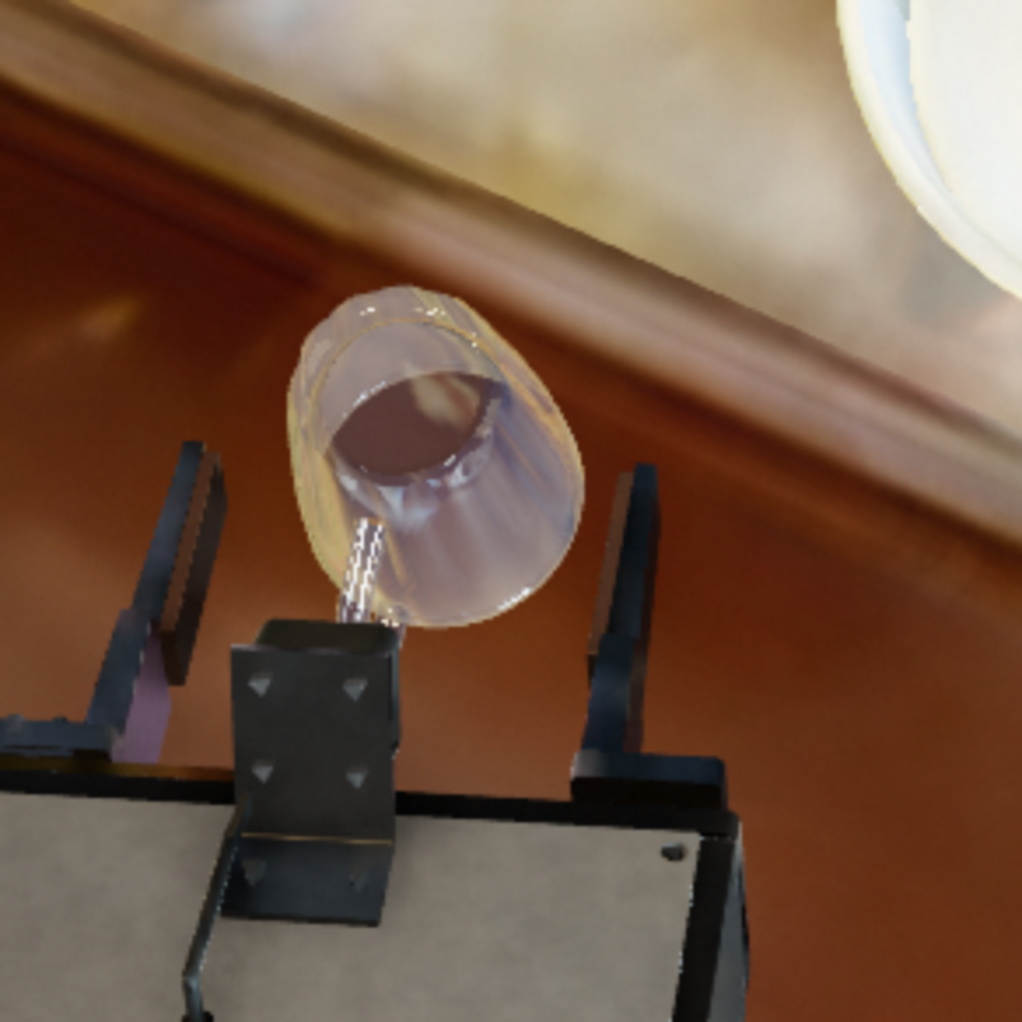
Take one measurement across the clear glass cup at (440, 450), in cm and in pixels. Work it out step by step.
Actual size ~ 5.3 cm
Edge pixels: (297, 498), (559, 411)
Apparent size = sqrt((559 - 297)**2 + (498 - 411)**2) = 276 px
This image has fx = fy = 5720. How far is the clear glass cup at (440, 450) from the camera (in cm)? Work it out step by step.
Distance from the camera = focal length * actual size / apparent size = 5720 * 5.3 / 276 = 109.8 cm
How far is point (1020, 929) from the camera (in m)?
1.058
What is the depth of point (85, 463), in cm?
110.0
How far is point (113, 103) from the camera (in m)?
1.107
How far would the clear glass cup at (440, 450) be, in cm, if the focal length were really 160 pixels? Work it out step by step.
Distance from the camera = focal length * actual size / apparent size = 160 * 5.3 / 276 = 3.1 cm
